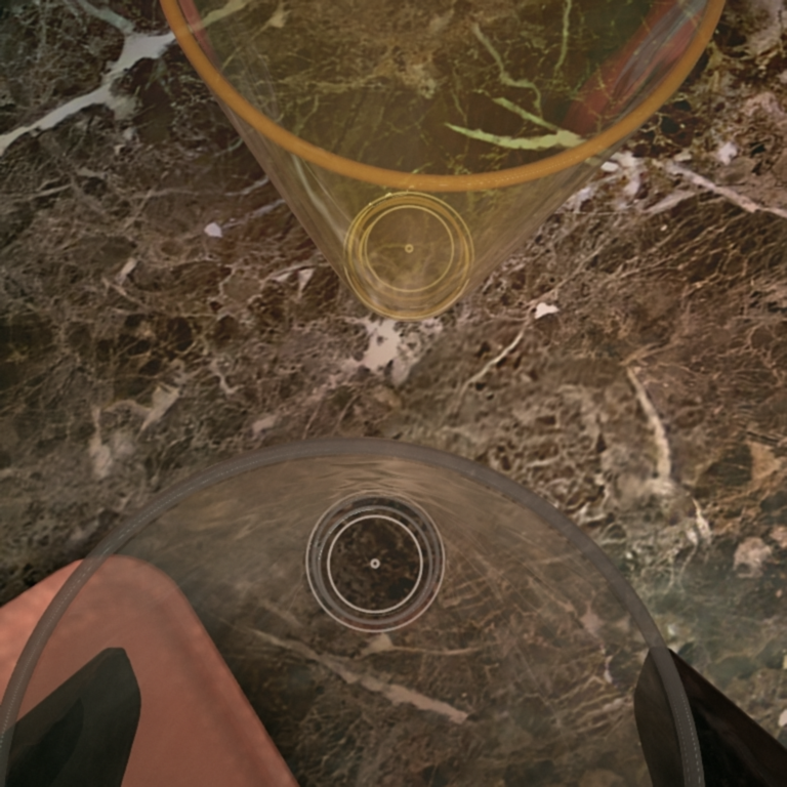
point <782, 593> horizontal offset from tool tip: Right by 5.8 in.
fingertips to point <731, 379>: 7.3 in.
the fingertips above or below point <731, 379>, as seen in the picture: Below.
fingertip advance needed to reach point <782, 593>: 3.2 in.
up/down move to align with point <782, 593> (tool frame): Down by 2.9 in.
